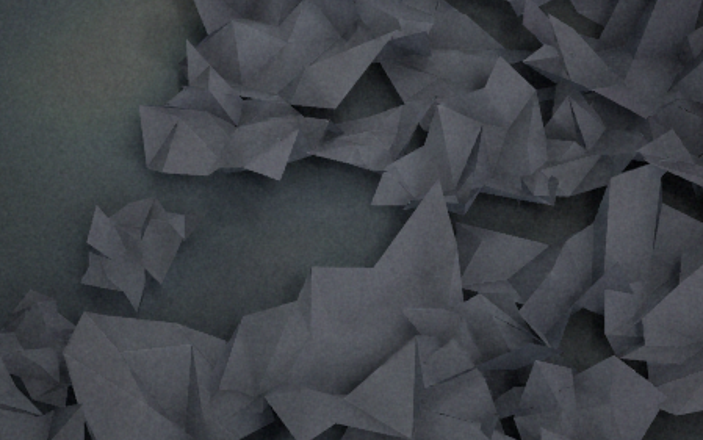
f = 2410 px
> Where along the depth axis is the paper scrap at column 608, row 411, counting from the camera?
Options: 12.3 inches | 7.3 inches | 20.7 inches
20.7 inches
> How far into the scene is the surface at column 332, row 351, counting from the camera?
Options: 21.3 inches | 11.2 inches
21.3 inches
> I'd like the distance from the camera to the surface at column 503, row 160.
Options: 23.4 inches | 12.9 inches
23.4 inches
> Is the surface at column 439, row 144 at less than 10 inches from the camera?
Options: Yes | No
No
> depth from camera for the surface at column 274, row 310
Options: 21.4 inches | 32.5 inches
21.4 inches
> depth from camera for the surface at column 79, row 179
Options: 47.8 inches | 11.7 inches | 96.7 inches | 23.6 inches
23.6 inches
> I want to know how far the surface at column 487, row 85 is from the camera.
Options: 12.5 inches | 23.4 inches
23.4 inches
